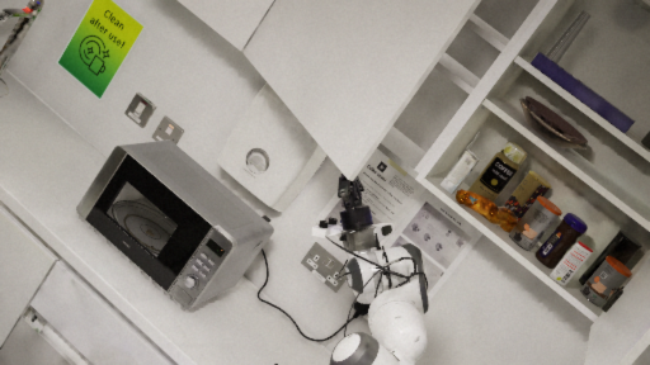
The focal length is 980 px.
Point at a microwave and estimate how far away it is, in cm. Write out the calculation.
Pixel: (220, 231)
Edge pixels: (102, 164), (242, 275)
Apparent size = sqrt((242 - 102)^2 + (275 - 164)^2) = 179 px
Physical size: about 50.9 cm
Distance = focal length * physical size / apparent size = 980 * 50.9 / 179 = 278.7 cm
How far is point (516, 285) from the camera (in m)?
2.77
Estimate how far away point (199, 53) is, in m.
3.06
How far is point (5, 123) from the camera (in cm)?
299.5
